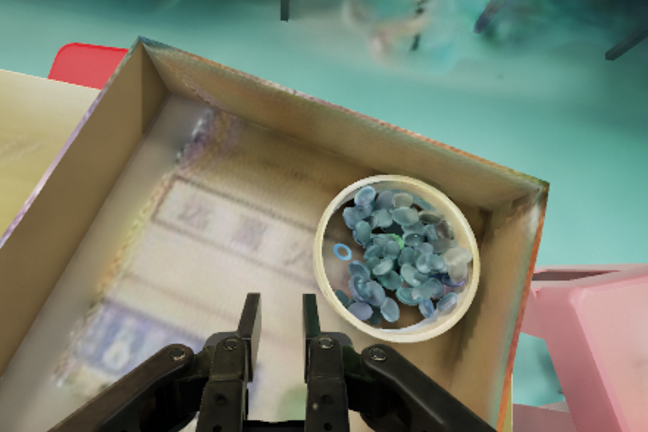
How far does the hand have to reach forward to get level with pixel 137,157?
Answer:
14cm.
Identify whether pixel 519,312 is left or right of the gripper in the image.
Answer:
Right.
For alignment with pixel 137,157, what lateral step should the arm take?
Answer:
13cm left.
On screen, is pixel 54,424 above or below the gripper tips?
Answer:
Below.
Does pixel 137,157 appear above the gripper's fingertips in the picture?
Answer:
Yes.
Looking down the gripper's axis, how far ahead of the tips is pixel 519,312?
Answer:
3cm.
